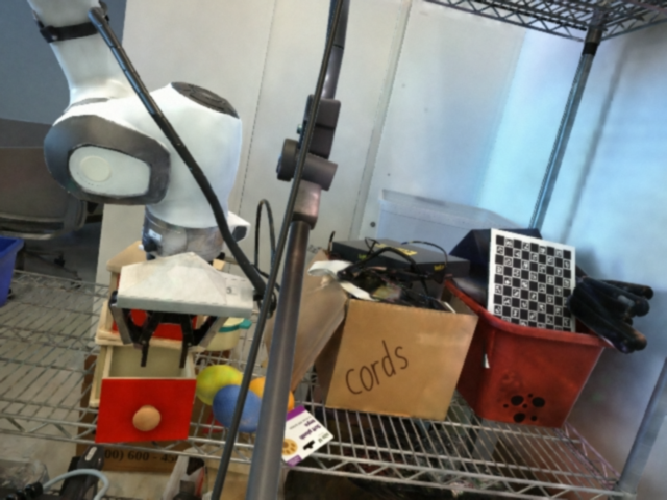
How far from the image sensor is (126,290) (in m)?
0.449

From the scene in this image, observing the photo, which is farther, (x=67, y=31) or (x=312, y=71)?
(x=312, y=71)

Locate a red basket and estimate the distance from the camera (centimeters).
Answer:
[512,393], 87.1 centimeters

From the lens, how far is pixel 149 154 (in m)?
0.437

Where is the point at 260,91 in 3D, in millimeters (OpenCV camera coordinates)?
(-259, -561, 1663)

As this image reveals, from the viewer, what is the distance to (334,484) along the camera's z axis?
1.065 meters

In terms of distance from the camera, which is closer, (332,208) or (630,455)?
(630,455)

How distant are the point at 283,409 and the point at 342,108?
154.9cm

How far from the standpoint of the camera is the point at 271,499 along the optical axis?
0.235 metres

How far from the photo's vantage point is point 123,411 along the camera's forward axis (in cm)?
60.7

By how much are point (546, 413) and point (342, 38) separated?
0.811 meters

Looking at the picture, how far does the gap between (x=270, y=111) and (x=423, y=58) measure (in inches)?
22.51

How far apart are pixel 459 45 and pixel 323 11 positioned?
0.485 metres

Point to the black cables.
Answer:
(349,274)

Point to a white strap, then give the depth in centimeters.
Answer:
[319, 267], 87.7 centimeters

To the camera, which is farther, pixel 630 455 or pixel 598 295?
pixel 598 295

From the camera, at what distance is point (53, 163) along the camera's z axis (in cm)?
42.7

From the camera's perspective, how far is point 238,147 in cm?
48.5

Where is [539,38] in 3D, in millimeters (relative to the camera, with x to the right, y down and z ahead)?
(669, -690, 1531)

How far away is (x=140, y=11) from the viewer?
5.142 ft
